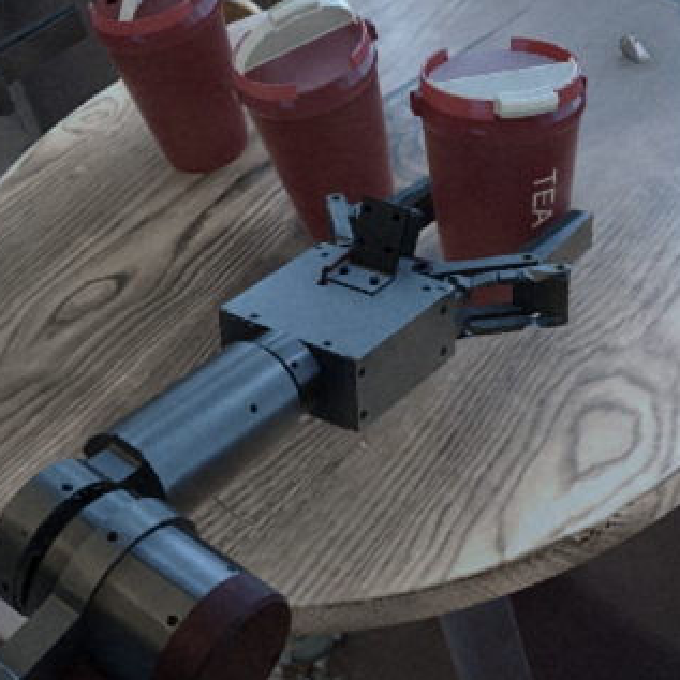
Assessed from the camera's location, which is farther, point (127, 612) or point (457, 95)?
point (457, 95)

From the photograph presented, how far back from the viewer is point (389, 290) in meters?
0.764

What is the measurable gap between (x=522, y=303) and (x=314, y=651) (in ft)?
4.097

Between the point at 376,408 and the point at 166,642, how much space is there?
192 millimetres

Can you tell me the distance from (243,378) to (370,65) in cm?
29.8

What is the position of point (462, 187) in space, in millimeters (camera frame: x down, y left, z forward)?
(-79, -63, 824)

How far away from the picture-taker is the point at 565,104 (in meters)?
0.801

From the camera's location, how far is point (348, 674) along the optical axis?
6.587 ft

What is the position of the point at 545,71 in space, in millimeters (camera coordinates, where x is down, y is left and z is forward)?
(-138, -106, 820)

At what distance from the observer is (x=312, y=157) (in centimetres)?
94.8

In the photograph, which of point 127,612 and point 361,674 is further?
point 361,674

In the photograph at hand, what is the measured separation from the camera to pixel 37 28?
93.8 cm

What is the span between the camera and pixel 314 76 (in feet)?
3.026

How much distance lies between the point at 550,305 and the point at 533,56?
0.144 meters

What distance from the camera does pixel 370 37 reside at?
945 millimetres

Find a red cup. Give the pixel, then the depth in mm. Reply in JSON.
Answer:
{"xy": [518, 185], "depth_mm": 815}

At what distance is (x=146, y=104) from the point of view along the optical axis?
1.061 meters

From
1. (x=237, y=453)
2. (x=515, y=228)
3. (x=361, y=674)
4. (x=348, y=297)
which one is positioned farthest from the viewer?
(x=361, y=674)
